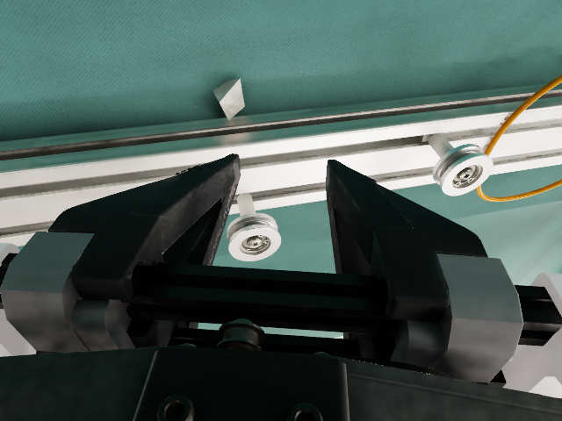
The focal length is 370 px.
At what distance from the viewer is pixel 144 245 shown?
0.271ft

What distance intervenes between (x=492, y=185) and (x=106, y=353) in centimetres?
37.6

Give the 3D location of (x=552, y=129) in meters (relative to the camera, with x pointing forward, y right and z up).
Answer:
(0.269, 0.197, 0.059)

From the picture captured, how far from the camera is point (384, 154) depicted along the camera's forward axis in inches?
9.79

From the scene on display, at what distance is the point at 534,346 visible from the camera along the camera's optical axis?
0.294 feet

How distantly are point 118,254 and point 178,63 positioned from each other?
0.15 metres

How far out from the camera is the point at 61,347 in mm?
83

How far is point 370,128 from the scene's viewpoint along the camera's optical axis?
9.05 inches

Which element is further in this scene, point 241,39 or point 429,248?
point 241,39

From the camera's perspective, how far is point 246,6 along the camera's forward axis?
19.0 centimetres

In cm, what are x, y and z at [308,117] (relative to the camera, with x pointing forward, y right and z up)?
(23.6, 1.8, 6.0)

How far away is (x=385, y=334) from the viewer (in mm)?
88

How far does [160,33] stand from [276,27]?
2.40 inches

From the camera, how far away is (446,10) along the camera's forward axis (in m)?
0.22

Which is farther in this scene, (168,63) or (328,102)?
(328,102)

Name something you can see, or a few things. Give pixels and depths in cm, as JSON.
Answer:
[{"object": "white trapezoid", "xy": [230, 103], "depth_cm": 21.8}]

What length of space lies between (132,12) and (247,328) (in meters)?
0.17

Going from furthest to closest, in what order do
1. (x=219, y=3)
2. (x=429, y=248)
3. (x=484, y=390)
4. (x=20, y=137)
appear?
(x=20, y=137) > (x=219, y=3) > (x=429, y=248) > (x=484, y=390)
